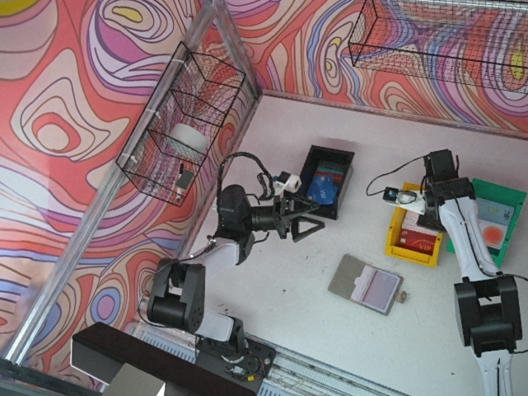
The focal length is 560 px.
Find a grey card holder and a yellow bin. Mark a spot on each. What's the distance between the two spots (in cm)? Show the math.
Grey card holder: at (380, 296), depth ≈ 132.7 cm
Yellow bin: at (399, 214), depth ≈ 137.0 cm
Gap across the image ≈ 20.0 cm
Depth gap = 137.0 − 132.7 = 4.3 cm
Distance = √(gap across the image² + depth gap²) = √(20.0² + 4.3²) = 20.5 cm
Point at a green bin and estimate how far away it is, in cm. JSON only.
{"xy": [510, 200], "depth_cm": 131.8}
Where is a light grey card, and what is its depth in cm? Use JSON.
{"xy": [494, 216], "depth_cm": 133.5}
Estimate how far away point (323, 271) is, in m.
1.420
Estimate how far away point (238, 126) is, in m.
1.781
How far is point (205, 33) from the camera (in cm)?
144.8
